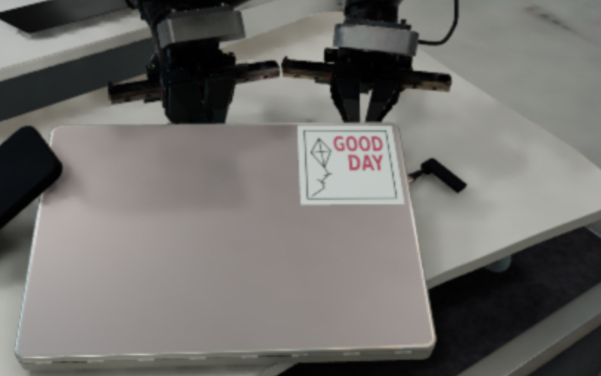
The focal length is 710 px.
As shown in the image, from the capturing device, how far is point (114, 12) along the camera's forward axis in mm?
845

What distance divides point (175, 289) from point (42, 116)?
13.49 inches

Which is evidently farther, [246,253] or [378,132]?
[378,132]

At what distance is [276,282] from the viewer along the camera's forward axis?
57.3 centimetres

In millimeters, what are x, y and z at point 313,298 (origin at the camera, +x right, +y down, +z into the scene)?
(10, 89, 567)

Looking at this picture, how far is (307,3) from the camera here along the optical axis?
100.74 inches

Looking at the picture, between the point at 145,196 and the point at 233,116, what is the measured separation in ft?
0.740

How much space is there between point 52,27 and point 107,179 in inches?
10.66

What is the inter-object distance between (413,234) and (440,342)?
0.655 ft

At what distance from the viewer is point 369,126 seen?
2.210 feet

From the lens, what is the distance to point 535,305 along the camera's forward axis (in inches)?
31.51

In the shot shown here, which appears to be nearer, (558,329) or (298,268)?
(298,268)

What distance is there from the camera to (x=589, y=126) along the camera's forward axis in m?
2.043

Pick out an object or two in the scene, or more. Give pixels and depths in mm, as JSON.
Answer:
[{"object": "laptop", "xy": [142, 221], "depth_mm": 598}]

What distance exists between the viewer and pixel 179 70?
2.224ft

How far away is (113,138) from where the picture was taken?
64.7 cm

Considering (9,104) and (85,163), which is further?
(9,104)

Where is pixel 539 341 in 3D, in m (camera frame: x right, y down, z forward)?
(0.256, 0.164, 0.760)
